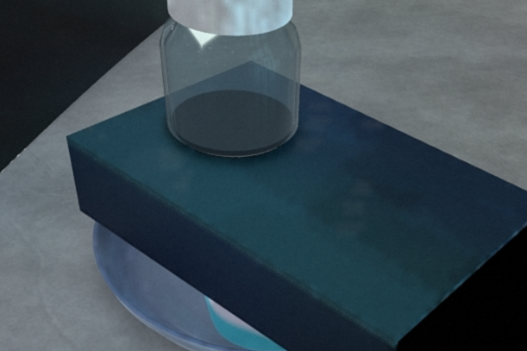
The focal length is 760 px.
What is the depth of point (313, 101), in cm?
50.9
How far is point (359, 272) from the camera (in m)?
0.38
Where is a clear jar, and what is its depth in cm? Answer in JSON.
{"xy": [239, 75], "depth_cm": 40.6}
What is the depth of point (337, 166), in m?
0.45
